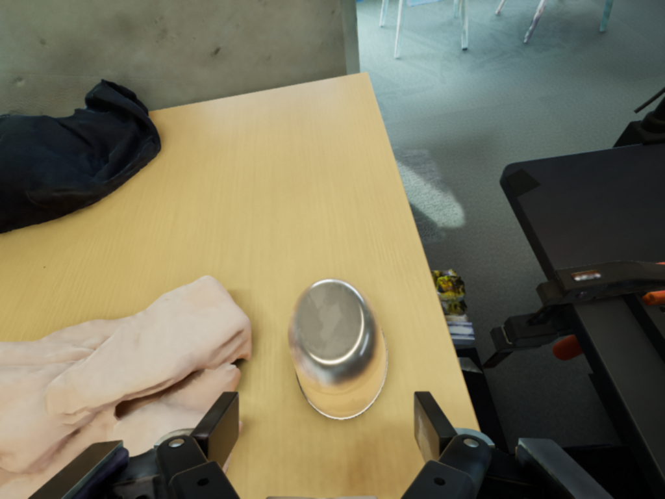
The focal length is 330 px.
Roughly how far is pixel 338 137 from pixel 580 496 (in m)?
0.387

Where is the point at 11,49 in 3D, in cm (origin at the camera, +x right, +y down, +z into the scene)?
(-41.6, -25.9, 42.1)

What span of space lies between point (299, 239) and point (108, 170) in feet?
0.917

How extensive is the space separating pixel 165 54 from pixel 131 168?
168 millimetres

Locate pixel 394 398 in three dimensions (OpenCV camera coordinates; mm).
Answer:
(44, 107, 233)

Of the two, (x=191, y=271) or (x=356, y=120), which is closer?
(x=191, y=271)

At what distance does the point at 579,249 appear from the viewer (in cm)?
28.1

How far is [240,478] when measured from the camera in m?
0.219

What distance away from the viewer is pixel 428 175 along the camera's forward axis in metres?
1.355

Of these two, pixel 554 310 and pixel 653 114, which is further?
pixel 653 114

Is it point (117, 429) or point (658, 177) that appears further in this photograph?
point (658, 177)

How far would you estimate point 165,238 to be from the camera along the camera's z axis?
1.147 feet

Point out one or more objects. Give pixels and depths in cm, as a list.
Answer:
- shiny metal cup (333, 334): 20.3 cm
- black clothing (33, 158): 36.3 cm

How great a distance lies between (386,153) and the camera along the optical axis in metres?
0.379

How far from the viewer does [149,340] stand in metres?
0.212

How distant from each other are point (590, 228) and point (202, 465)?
1.127 ft

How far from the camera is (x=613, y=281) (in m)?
0.216

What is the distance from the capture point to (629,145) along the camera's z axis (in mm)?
351
